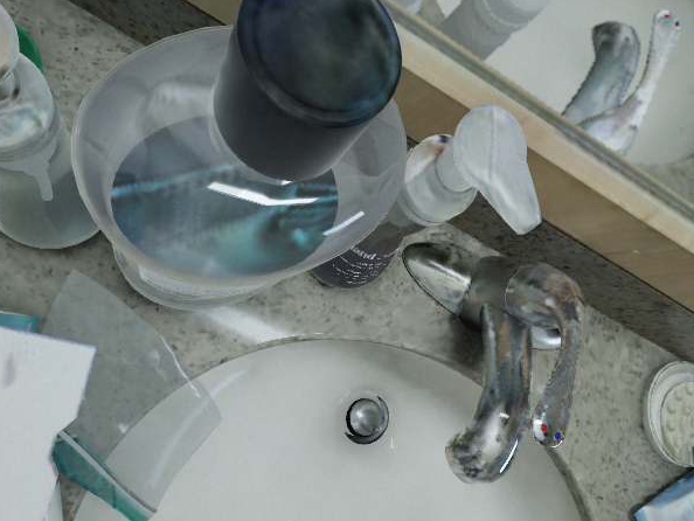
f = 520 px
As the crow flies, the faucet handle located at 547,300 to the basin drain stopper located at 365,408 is 0.256 meters.
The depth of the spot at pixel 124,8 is 0.339 meters.
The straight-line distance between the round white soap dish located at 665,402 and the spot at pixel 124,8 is 0.533 meters.
